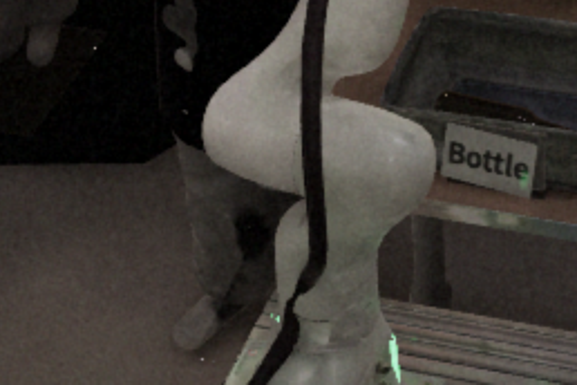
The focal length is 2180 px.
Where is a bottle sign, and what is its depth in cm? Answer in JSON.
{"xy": [513, 157], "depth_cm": 253.3}
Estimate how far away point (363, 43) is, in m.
2.231
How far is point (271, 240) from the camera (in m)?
3.615
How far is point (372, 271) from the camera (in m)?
2.342
